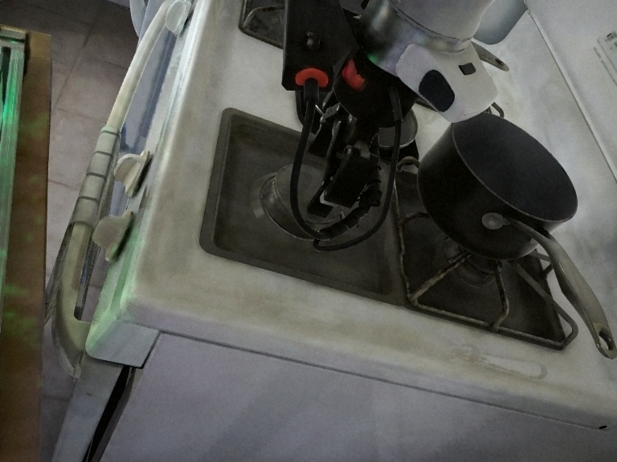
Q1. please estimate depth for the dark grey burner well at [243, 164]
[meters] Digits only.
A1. 0.644

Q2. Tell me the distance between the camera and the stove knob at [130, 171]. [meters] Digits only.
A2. 0.618

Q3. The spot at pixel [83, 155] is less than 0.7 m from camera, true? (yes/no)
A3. no

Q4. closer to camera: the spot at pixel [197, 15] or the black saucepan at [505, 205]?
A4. black saucepan at [505, 205]

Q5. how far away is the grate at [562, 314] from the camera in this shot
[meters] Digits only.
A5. 0.638

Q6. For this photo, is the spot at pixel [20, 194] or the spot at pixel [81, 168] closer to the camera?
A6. spot at pixel [20, 194]

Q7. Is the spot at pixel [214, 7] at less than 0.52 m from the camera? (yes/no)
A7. no

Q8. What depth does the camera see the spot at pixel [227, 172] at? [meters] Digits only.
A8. 0.626

